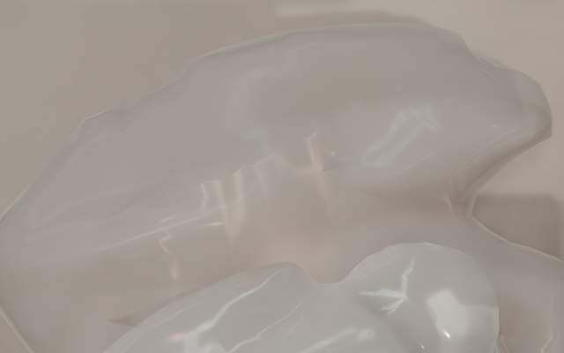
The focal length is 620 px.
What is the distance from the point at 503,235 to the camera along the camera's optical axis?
144 mm

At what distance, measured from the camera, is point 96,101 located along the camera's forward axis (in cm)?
13.7

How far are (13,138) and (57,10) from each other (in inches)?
1.17

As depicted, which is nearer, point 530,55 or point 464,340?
point 464,340

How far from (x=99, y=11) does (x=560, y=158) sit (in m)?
0.108

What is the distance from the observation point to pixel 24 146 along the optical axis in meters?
0.137

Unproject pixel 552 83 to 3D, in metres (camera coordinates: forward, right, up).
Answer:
(0.141, 0.061, 0.021)

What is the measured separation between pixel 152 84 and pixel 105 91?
1.0 centimetres

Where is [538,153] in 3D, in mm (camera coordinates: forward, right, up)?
(142, 58, 5)

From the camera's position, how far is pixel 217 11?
0.447 ft

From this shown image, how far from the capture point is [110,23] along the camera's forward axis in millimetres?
135

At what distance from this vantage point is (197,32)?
0.447 feet

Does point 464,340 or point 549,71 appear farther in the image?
point 549,71

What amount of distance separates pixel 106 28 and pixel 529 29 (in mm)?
93

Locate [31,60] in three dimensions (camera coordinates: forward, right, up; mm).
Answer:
(135, -54, 25)

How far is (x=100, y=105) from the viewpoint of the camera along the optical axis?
0.449 ft

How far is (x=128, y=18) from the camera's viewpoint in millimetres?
135

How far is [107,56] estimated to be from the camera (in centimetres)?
13.6
